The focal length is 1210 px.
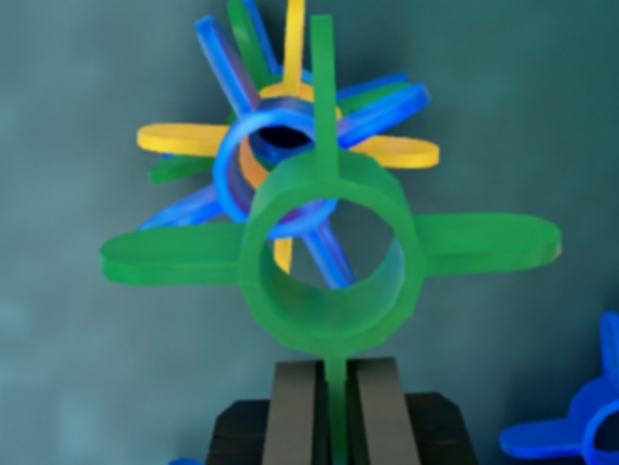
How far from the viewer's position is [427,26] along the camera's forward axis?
0.272 meters

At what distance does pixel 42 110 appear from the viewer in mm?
280

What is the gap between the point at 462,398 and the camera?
29.4 cm

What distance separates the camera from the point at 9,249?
28.8 cm

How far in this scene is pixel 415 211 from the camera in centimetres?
28.3

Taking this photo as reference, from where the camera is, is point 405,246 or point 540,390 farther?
point 540,390

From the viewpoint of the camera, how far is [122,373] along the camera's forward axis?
0.295 metres

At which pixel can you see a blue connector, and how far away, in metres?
(237, 193), 0.208 metres

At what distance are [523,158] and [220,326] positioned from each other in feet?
0.269

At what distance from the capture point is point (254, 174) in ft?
0.754

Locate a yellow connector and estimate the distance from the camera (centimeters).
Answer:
[215, 134], 22.9 centimeters

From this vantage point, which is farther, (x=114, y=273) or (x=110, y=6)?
(x=110, y=6)

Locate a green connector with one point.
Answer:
[431,253]

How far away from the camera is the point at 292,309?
0.490 feet

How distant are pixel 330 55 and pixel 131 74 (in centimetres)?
14.7

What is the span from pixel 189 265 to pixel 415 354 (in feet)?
0.516

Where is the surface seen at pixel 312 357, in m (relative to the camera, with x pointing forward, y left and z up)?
(0.292, -0.001, -0.030)

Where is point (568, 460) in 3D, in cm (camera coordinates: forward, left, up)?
(29.7, -6.4, -5.6)

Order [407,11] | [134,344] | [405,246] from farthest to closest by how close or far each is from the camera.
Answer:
[134,344] > [407,11] > [405,246]

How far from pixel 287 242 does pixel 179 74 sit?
0.227 ft
